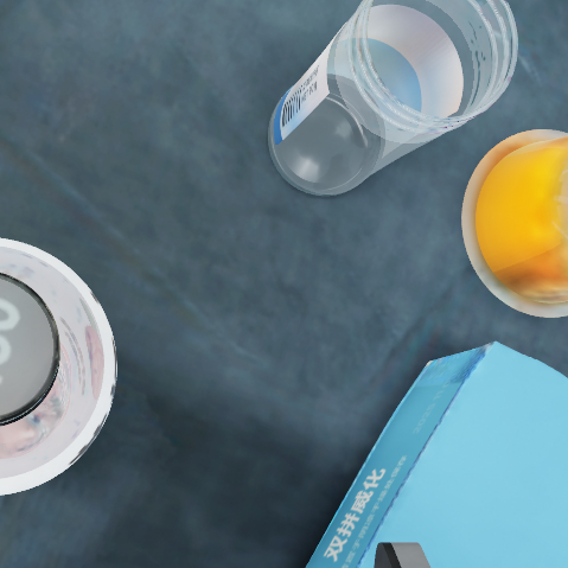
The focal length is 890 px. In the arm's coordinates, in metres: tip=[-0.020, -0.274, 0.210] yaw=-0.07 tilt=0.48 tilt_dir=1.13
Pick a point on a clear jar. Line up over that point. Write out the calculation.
Clear jar: pixel (410, 29)
Where the gripper would land: (63, 480)
Gap right in the picture ≈ 0.126 m
Gap up in the picture ≈ 0.176 m
Picture right, in the arm's axes = (cos(yaw), sin(yaw)) = (cos(-0.07), sin(-0.07)) = (0.998, -0.070)
Picture up, in the arm's axes = (-sin(yaw), cos(yaw)) = (0.070, 0.998)
Move = gap right * picture right + gap up * picture up = 0.126 * (0.998, -0.070) + 0.176 * (0.070, 0.998) = (0.138, 0.167) m
Target = tip + move = (-0.020, -0.274) + (0.138, 0.167) = (0.118, -0.107) m
Distance to move = sqrt(0.138^2 + 0.167^2) = 0.217 m
Already lined up (within 0.02 m)? 0.217 >= 0.02, so no
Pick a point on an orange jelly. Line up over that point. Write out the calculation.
Orange jelly: pixel (542, 189)
Where the gripper would land: (63, 480)
Gap right in the picture ≈ 0.202 m
Gap up in the picture ≈ 0.125 m
Picture right, in the arm's axes = (cos(yaw), sin(yaw)) = (cos(-0.07), sin(-0.07)) = (0.998, -0.070)
Picture up, in the arm's axes = (-sin(yaw), cos(yaw)) = (0.070, 0.998)
Move = gap right * picture right + gap up * picture up = 0.202 * (0.998, -0.070) + 0.125 * (0.070, 0.998) = (0.210, 0.111) m
Target = tip + move = (-0.020, -0.274) + (0.210, 0.111) = (0.190, -0.163) m
Distance to move = sqrt(0.210^2 + 0.111^2) = 0.238 m
Already lined up (within 0.02 m)? 0.238 >= 0.02, so no
